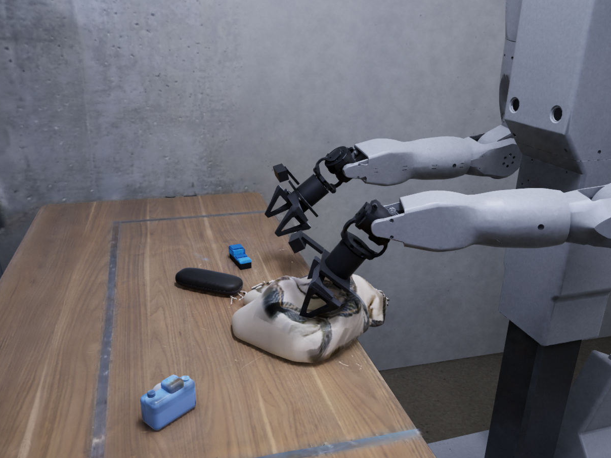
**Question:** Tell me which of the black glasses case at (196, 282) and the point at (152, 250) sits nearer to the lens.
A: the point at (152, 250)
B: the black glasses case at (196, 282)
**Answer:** B

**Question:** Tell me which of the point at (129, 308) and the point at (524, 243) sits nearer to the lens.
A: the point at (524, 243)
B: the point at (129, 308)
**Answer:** A

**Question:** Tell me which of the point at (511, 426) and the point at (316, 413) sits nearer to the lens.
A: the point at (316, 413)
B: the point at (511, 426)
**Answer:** A

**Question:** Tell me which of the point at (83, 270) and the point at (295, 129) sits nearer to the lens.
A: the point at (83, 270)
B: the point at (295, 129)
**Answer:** A

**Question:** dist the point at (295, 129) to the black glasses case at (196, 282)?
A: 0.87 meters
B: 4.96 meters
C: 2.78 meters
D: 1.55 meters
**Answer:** A

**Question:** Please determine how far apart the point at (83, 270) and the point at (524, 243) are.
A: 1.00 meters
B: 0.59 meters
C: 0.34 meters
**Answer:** A

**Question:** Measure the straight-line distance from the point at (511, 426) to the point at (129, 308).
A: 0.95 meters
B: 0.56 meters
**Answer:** A

